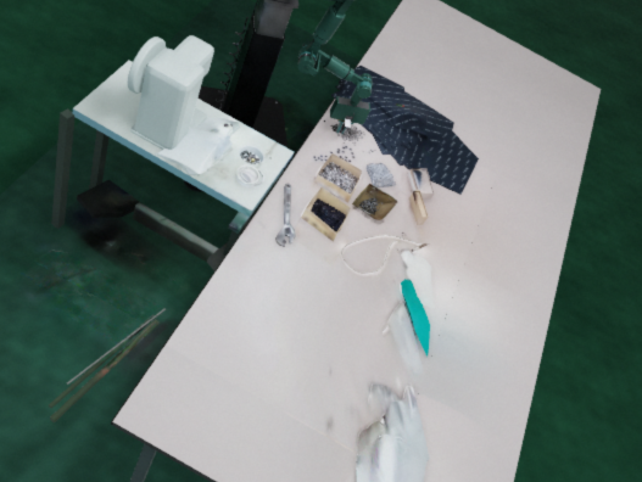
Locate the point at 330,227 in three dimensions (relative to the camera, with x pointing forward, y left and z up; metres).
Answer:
(2.829, -0.038, 0.055)

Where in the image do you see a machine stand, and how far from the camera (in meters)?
(115,102), 2.879 meters

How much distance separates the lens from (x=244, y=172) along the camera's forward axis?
287.7 centimetres

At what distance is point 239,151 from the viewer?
2943 millimetres

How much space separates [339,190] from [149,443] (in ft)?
4.174

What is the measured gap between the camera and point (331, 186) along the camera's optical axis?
9.644ft

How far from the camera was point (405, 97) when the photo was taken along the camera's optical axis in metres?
3.466

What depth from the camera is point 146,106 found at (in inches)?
105.57

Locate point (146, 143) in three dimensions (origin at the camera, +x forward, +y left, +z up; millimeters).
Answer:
(2809, 676, 381)

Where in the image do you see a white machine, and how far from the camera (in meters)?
[191, 138], 2.845 meters

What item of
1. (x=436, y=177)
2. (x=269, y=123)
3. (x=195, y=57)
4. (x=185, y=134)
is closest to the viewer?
(x=195, y=57)

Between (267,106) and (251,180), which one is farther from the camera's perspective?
(267,106)

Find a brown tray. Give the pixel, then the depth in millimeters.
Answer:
[390, 202], 2999 millimeters

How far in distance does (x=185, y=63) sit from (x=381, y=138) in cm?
100.8

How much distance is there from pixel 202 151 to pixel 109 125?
1.235ft

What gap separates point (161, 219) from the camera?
3.213 m

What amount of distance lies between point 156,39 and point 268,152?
66.3 cm

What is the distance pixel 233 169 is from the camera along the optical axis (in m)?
2.874

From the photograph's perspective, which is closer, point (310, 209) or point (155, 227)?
point (310, 209)

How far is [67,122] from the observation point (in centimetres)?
280.3
